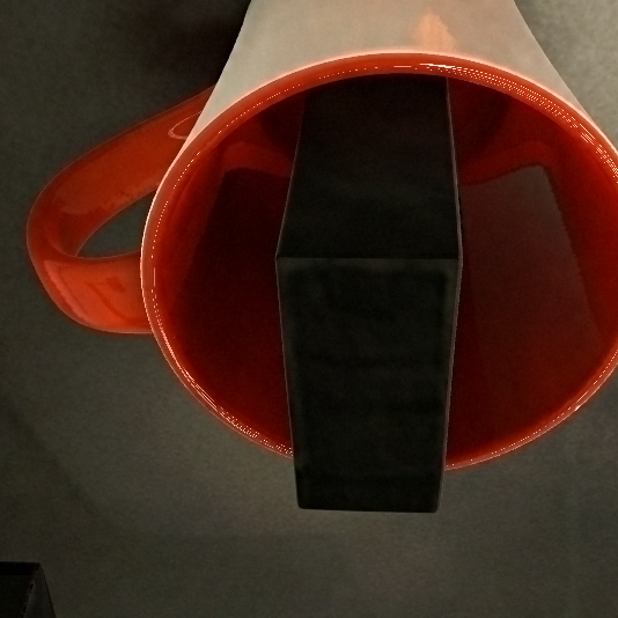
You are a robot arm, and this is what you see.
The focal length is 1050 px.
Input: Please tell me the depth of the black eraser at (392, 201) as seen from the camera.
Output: 163 mm
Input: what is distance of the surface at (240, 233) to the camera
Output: 235 mm
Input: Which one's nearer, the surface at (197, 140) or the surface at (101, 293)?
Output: The surface at (197, 140)
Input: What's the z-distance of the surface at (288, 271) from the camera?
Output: 153 mm
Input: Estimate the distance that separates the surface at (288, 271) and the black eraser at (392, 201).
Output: 22 mm
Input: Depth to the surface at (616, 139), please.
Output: 287 mm
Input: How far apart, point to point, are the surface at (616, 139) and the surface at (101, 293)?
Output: 155 mm
